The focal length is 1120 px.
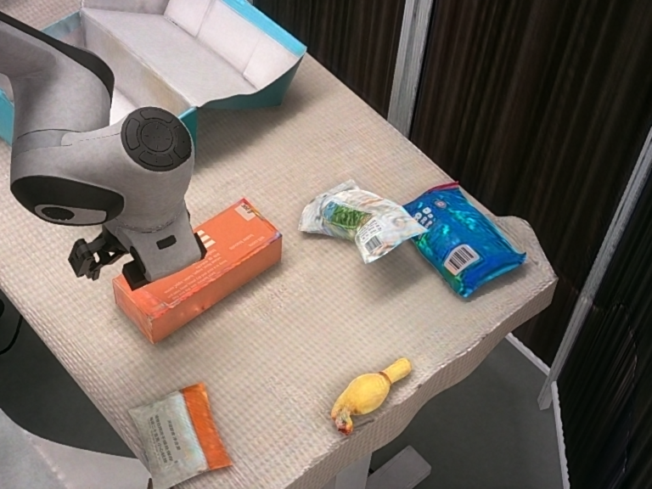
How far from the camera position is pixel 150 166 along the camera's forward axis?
1.064 m

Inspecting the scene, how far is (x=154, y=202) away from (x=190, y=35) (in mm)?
757

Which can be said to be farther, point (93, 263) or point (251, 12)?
point (251, 12)

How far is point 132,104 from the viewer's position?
5.605 ft

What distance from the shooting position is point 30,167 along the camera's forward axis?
107.3 cm

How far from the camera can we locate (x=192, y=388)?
1405 mm

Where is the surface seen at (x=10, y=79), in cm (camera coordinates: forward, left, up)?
(111.6, 31.5, 16.5)

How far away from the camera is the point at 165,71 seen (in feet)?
5.340

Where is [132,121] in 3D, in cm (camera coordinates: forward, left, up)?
(107.0, 18.6, 11.8)

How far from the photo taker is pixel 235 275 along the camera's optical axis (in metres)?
1.486

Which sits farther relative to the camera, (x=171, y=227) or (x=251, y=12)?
(x=251, y=12)

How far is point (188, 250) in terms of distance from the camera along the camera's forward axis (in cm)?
120.2

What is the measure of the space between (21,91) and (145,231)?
192mm

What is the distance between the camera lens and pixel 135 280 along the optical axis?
120.2cm

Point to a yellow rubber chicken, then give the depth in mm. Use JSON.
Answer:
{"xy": [360, 402], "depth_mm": 1378}

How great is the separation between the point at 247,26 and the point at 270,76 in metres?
0.092

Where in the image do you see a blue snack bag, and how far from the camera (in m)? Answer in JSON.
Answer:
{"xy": [451, 223], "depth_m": 1.551}

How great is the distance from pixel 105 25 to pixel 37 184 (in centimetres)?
65.7
